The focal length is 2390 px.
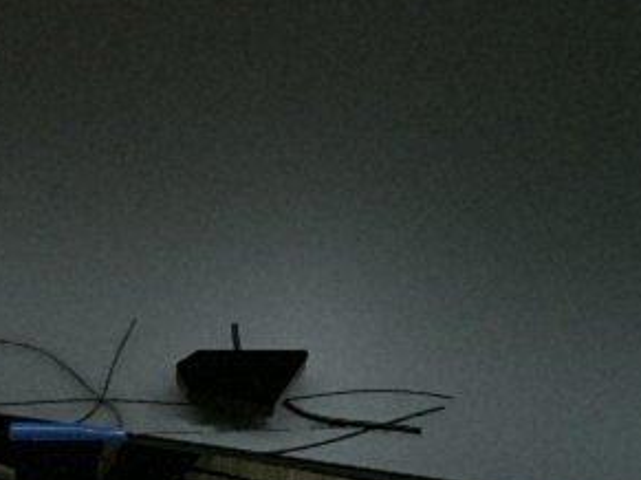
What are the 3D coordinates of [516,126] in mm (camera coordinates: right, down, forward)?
(242, -140, 2965)

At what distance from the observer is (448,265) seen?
287.9 cm

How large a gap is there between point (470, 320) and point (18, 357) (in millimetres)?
536

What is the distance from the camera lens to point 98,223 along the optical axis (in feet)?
9.402

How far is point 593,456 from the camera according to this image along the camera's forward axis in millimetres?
2792

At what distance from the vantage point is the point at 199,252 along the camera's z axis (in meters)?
2.861

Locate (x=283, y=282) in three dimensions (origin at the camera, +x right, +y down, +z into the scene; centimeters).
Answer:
(-4.5, 5.1, 285.3)

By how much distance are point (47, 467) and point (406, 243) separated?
739 mm

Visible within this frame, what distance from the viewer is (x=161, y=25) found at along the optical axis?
2985 millimetres

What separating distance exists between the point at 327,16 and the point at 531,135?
0.299m

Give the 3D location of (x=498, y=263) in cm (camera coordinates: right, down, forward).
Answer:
(21.4, 2.8, 288.6)

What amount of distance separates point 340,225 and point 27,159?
389 millimetres

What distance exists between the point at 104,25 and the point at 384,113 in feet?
1.205

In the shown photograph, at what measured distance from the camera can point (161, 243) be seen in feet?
9.388

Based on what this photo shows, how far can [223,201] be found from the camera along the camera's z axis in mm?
2891

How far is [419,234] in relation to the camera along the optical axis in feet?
9.492

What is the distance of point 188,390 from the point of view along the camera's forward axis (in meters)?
2.737
